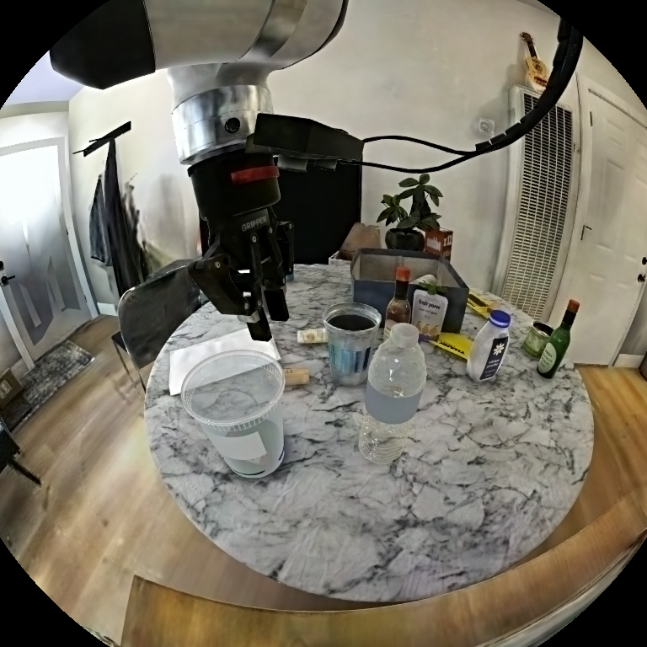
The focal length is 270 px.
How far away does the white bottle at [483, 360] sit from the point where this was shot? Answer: around 41.4 cm
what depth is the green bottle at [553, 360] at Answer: around 40.5 cm
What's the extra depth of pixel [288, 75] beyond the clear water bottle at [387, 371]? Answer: around 81.0 cm
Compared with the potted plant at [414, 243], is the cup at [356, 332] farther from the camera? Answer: no
